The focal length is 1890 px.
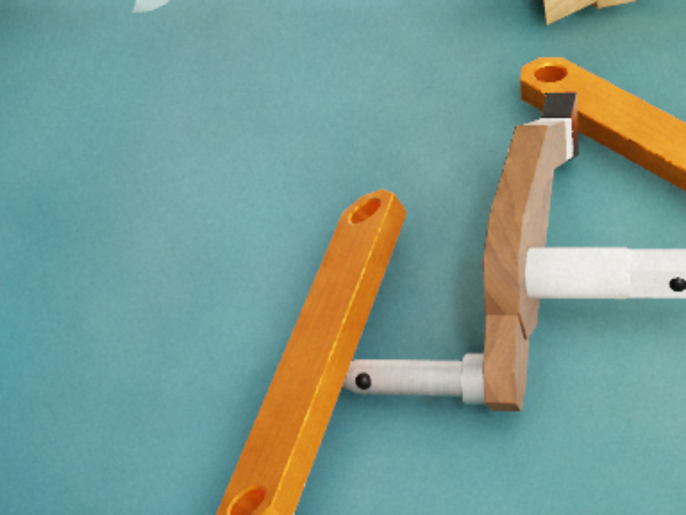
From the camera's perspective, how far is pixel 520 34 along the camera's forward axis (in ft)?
1.59

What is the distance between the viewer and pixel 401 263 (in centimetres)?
41.3

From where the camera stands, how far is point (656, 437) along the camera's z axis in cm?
36.4

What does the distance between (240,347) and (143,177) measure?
6.9 cm

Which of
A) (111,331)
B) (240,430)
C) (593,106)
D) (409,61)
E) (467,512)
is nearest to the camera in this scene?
(467,512)

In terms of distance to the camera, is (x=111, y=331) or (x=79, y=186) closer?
(x=111, y=331)

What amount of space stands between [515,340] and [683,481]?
0.137 ft

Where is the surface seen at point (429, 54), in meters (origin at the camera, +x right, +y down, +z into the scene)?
(0.022, -0.051, 0.479)

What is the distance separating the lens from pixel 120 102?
1.554 ft

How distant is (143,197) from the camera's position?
17.35 inches

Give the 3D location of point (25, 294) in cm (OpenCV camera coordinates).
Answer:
(-7.0, 0.8, 41.6)

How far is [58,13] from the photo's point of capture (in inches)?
20.13

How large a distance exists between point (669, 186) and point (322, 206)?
0.259ft

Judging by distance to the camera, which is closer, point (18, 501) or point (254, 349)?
point (18, 501)

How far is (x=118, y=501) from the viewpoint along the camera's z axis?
0.36 m

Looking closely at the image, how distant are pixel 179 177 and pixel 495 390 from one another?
11.4cm

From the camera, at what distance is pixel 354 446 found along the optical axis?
0.37 meters
